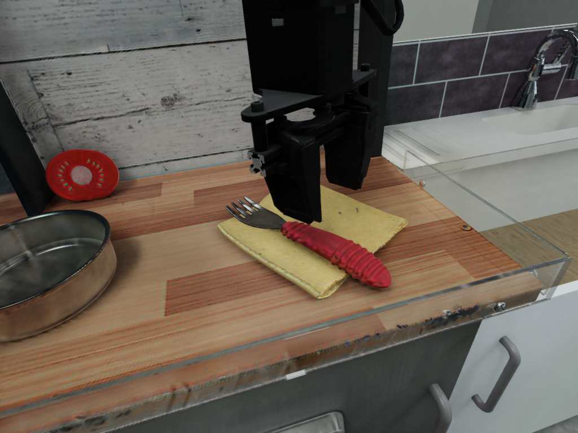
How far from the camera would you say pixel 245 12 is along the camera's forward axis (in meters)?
0.157

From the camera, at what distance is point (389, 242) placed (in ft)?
0.786

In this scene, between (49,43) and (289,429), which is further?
(49,43)

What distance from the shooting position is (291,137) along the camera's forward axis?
0.146 m

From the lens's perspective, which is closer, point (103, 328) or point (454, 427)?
point (103, 328)

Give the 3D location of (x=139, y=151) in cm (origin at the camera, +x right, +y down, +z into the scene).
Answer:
(-15.4, -6.6, 33.8)

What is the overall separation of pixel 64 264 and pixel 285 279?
0.162 meters

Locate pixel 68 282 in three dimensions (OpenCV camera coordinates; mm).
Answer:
(-125, 38, 187)

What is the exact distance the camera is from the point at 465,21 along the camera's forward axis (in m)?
0.930

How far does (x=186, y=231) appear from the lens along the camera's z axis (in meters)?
0.266

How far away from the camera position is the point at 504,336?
0.355m

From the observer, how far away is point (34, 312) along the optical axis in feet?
0.590

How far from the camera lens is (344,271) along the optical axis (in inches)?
8.06

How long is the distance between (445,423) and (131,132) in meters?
0.382

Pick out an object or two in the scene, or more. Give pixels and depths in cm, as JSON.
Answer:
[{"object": "red toy food", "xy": [94, 170], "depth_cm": 31.0}, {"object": "fork", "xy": [375, 275], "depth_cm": 19.5}]

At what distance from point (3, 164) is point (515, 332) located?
516 millimetres

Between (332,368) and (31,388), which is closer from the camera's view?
(31,388)

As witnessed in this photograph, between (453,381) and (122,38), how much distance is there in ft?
1.350
